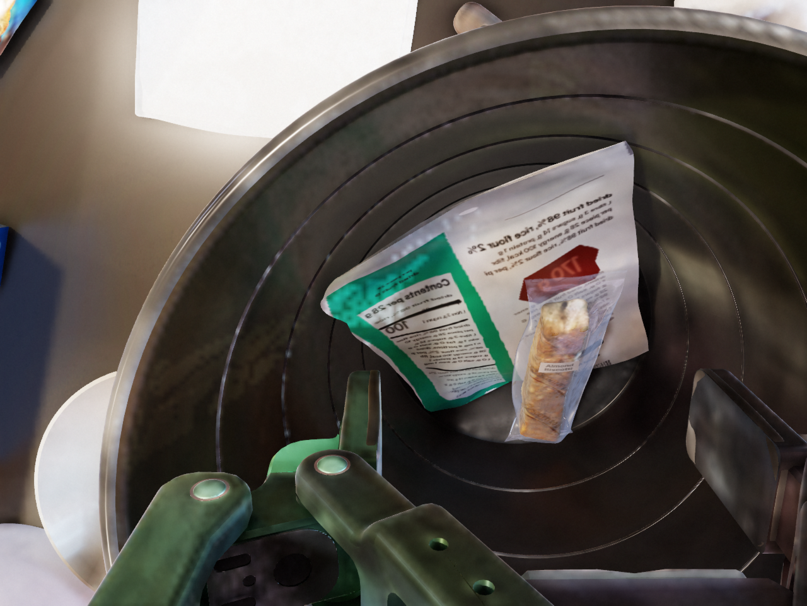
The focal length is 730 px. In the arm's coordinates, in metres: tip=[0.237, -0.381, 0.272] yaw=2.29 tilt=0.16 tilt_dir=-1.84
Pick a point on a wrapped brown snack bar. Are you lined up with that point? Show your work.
Wrapped brown snack bar: pixel (565, 331)
Spot straight below the gripper: (492, 273)
Offset right in the picture: about 0.036 m
Offset up in the picture: about -0.030 m
Picture right, in the arm's axes = (cos(yaw), sin(yaw)) = (cos(2.29), sin(2.29)) = (-0.659, 0.752)
Picture up, in the arm's axes = (-sin(yaw), cos(yaw)) = (-0.752, -0.659)
Move = offset right * picture right + offset up * picture up = 0.036 * (-0.659, 0.752) + (-0.030) * (-0.752, -0.659) = (-0.001, 0.047) m
Goal = tip + move = (0.237, -0.381) + (-0.001, 0.047) = (0.236, -0.334) m
Distance to move = sqrt((-0.001)^2 + 0.047^2) = 0.047 m
Lined up (within 0.02 m)? 0.047 >= 0.02, so no
